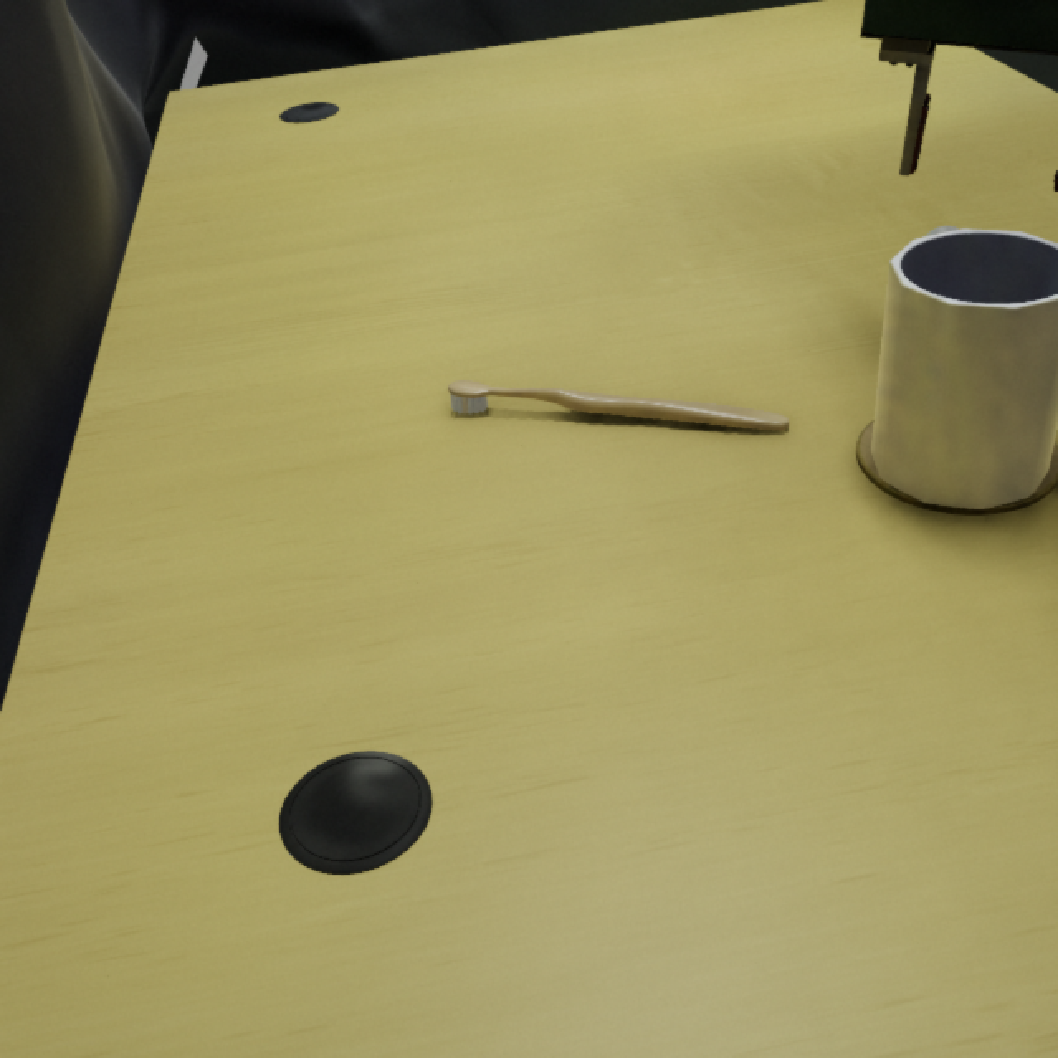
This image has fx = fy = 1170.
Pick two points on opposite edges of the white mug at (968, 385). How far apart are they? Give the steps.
Real size ≈ 13.2 cm
Edges: (957, 507), (984, 230)
Size in the image = √((984 - 957)² + (507 - 230)²) = 278 px
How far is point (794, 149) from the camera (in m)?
0.97
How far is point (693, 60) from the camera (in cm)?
119.7
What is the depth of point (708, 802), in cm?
43.8
